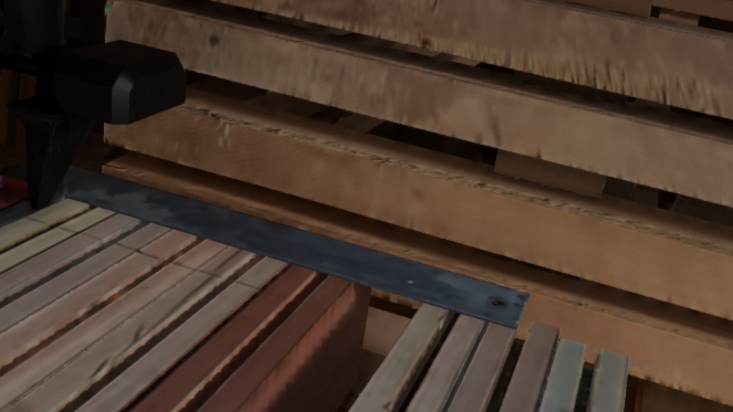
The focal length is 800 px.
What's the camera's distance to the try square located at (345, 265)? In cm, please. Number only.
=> 45.3
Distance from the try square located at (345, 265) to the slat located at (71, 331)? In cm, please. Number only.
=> 15.0
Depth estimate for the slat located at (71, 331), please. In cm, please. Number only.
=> 36.2
